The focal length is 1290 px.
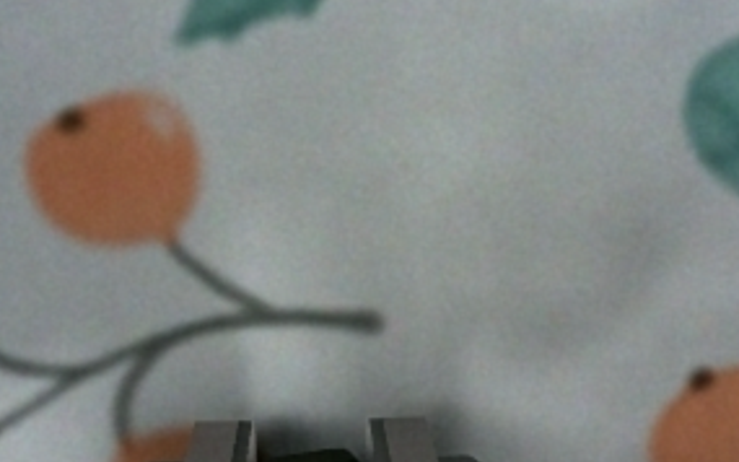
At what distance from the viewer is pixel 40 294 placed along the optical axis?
15.6cm

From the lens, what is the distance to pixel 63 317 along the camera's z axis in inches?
6.16

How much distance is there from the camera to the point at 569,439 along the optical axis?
0.537 ft

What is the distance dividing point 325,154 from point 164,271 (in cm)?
2.4

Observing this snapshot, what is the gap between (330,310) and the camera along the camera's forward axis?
0.158 meters

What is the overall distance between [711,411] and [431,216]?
44mm

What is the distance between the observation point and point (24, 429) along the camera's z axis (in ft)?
0.521

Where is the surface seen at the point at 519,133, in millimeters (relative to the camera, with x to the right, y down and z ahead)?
(18, -12, 155)

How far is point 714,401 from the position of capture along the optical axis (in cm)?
16.4

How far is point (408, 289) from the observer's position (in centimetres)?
15.8

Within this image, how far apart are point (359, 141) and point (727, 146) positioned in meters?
0.045

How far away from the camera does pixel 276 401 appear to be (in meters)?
0.160

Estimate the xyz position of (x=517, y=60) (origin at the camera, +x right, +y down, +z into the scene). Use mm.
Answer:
(18, -20, 153)

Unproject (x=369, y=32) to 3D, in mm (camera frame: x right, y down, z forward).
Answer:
(0, -23, 152)

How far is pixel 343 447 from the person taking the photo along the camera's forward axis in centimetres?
16.2

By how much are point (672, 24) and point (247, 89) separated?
0.169 ft
